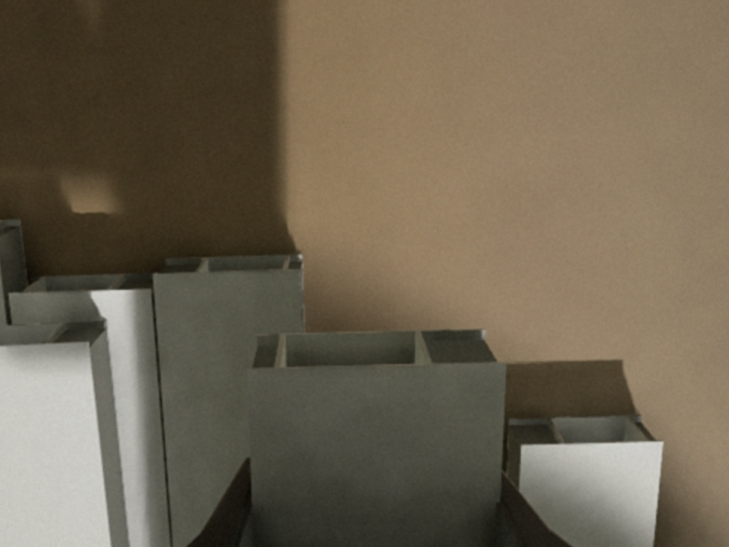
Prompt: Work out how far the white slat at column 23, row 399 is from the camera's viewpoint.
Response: Approx. 21.6 cm.

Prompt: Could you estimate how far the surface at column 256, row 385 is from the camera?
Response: Approx. 13.2 cm.

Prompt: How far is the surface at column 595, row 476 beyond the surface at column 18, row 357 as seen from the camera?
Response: Approx. 3.5 cm.

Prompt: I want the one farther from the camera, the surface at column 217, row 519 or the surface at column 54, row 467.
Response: The surface at column 54, row 467.

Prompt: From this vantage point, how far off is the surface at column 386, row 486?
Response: Approx. 13.7 cm.

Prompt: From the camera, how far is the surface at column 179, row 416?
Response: Approx. 23.9 cm.

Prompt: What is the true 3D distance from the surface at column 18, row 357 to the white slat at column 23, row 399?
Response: Approx. 1.2 cm.

